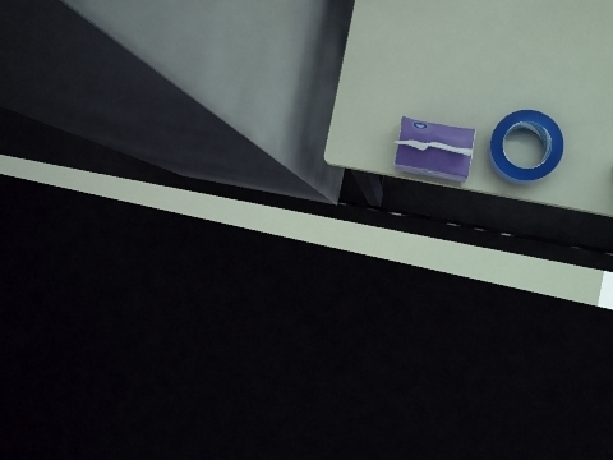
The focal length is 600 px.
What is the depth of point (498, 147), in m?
1.00
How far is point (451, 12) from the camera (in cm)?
107.4
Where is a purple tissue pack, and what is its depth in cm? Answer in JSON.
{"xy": [445, 153], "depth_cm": 99.2}
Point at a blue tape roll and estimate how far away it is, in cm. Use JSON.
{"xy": [506, 171], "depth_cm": 100.2}
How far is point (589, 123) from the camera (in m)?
1.04
